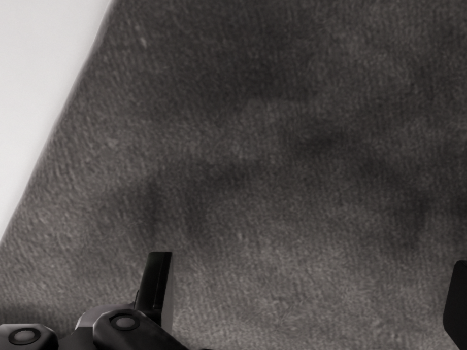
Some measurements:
Q: Identify whether the end effector should move up or down in the wrist image to point at the point at (0, 124). Return JSON.
A: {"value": "up"}
Q: How far ahead, along the approach direction, is the point at (258, 117) from the gripper fingers in millimetres? Return JSON.
A: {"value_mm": 12}
Q: gripper to the point at (258, 117): go left or go right? Return JSON.
A: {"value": "left"}
Q: Should the jaws be shifted right to match up with the point at (0, 124)? Return JSON.
A: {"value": false}
